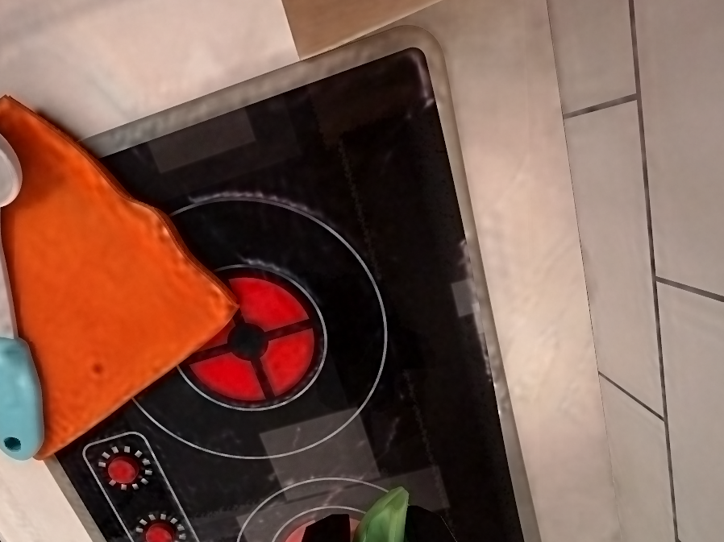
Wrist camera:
the depth at the orange square slab at (125, 272)?
A: 138 millimeters B: 61 millimeters C: 92 millimeters D: 41 millimeters
A

Compute the depth of the point at (272, 223) in camera coordinates.
A: 145 millimeters B: 77 millimeters
A

Compare the depth of the point at (57, 24) and the point at (597, 502). Which is farther?
A: the point at (597, 502) B: the point at (57, 24)
A

What's the distance from my viewpoint to the point at (592, 426)?
A: 315 millimeters B: 175 millimeters C: 97 millimeters
B

Is it the point at (176, 382) or the point at (40, 230) that's closer to the camera?
A: the point at (176, 382) B: the point at (40, 230)
B

How much distance separates the camera from the point at (47, 421)?
A: 148 millimeters B: 216 millimeters
A

